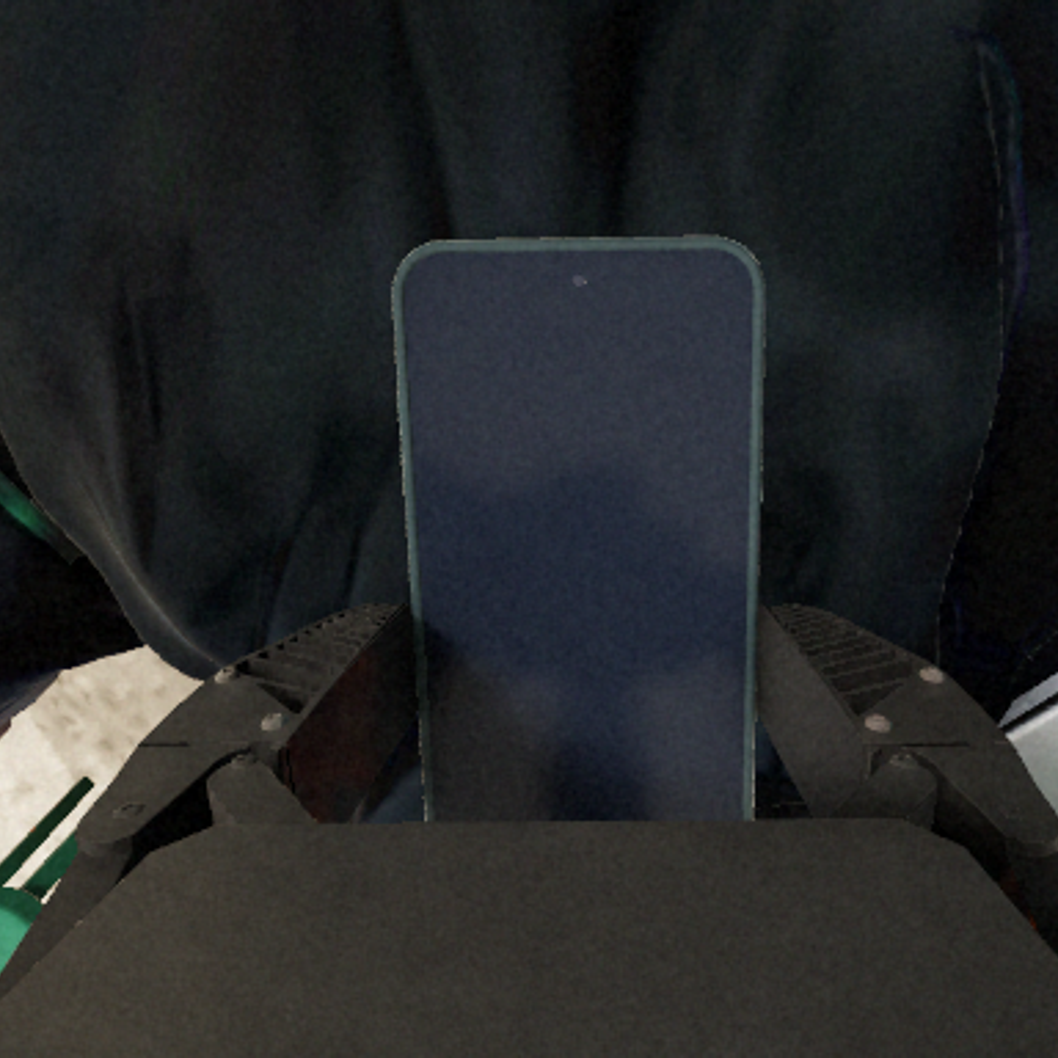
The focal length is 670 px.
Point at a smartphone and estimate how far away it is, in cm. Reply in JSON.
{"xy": [530, 563], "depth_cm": 15.0}
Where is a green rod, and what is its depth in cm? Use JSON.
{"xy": [26, 508], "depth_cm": 54.1}
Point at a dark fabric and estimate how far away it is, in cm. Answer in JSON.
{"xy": [100, 637], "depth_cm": 59.0}
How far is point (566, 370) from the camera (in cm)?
14.3
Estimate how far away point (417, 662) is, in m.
0.15
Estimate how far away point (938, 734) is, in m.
0.10
